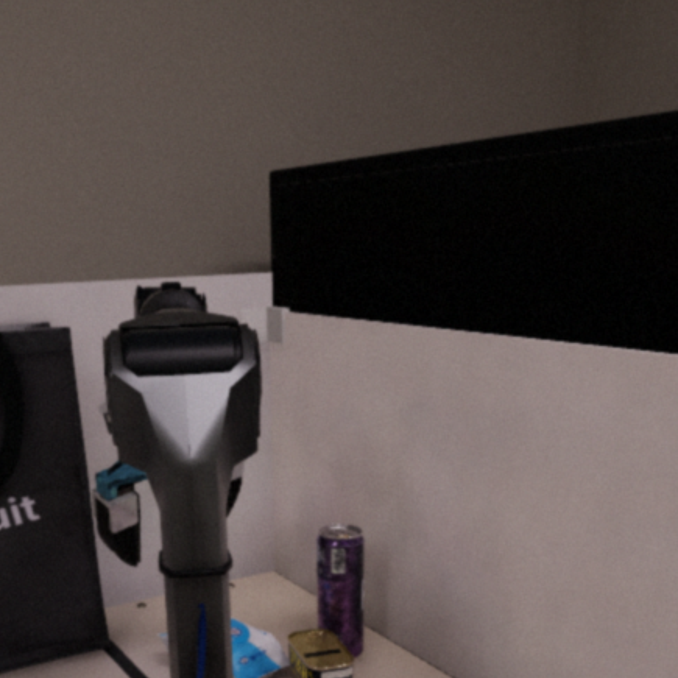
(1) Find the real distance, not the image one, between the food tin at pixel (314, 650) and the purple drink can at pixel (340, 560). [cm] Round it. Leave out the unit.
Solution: 11
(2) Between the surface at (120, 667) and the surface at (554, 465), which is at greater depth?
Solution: surface at (120, 667)
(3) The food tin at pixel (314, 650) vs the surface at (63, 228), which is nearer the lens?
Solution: food tin at pixel (314, 650)
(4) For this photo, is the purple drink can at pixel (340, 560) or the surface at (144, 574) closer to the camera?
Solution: purple drink can at pixel (340, 560)
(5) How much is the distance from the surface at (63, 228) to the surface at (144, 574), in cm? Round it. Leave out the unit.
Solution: 100
